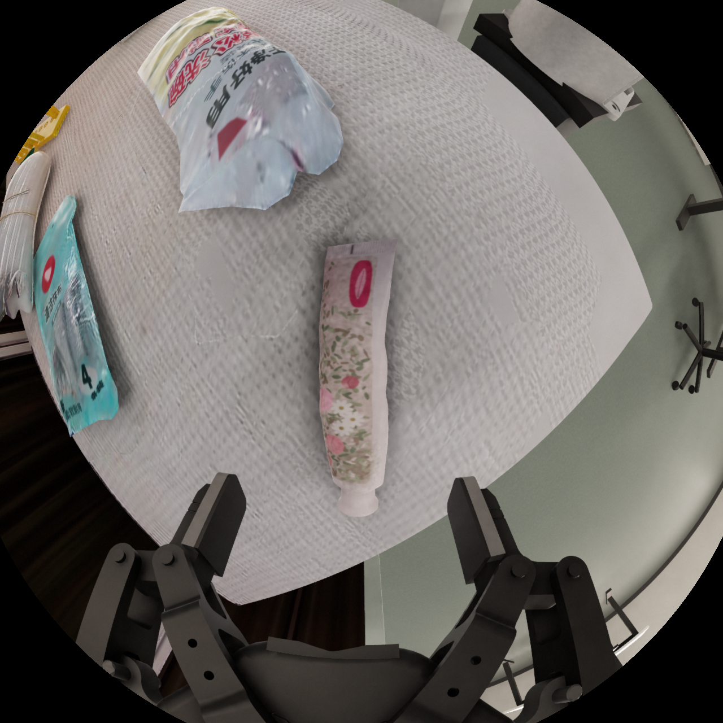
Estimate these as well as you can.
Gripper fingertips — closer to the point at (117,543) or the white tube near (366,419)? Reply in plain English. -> It would be the white tube near (366,419).
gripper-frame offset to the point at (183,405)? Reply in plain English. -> In the end effector's own frame, reaching the point at (183,405) takes a move of 14.2 cm left, 2.4 cm down and 9.0 cm forward.
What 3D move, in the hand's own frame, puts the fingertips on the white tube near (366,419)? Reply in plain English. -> Move the gripper 1.0 cm right, 1.5 cm down and 6.8 cm forward.
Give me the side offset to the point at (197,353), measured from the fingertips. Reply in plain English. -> My estimate is 12.0 cm left.
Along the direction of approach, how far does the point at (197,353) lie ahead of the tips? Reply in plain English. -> 10.0 cm along the approach axis.
